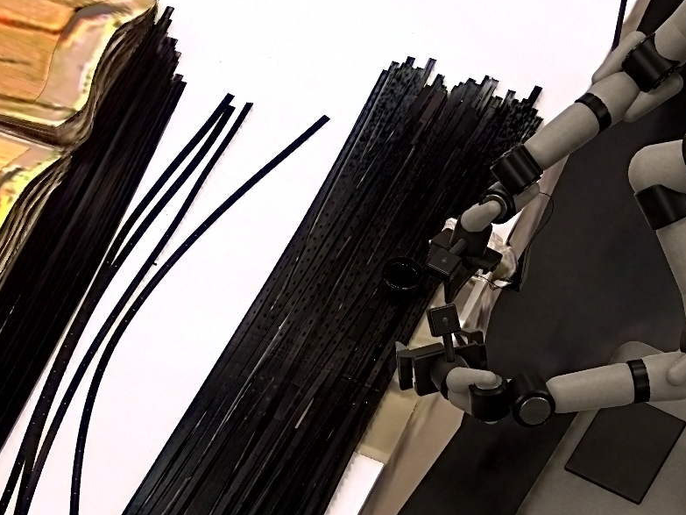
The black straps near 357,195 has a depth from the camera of 14.9ft.
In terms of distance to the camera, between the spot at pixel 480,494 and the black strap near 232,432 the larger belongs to the spot at pixel 480,494.
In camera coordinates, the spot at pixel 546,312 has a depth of 17.7ft.
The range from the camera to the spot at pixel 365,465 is 13.9ft.
